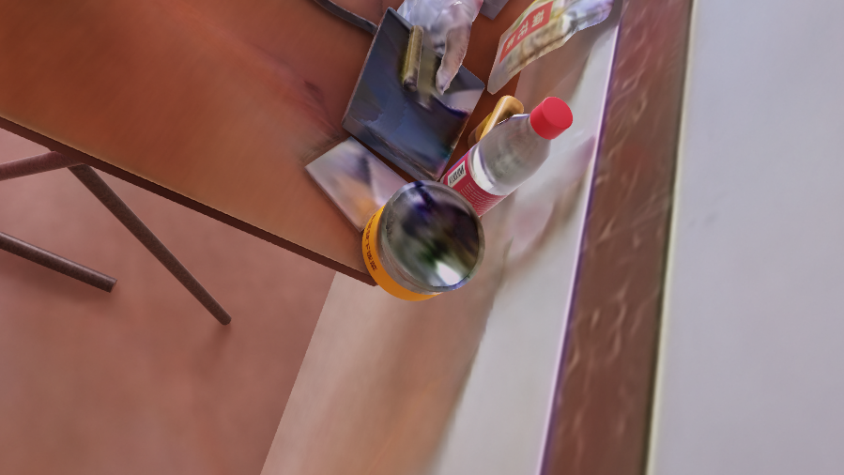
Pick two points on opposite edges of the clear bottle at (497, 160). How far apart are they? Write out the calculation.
Actual size: about 5.3 cm
Edges: (478, 141), (520, 184)
Size in the image = sqrt((520 - 478)^2 + (184 - 141)^2) = 60 px
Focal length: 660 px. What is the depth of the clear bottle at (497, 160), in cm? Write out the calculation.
Distance = focal length * actual size / size in the image = 660 * 5.3 / 60 = 58.3 cm
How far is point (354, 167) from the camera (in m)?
0.623
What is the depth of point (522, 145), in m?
0.546
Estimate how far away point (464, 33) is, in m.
0.667
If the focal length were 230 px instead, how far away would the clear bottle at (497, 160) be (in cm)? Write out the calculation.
Distance = focal length * actual size / size in the image = 230 * 5.3 / 60 = 20.3 cm
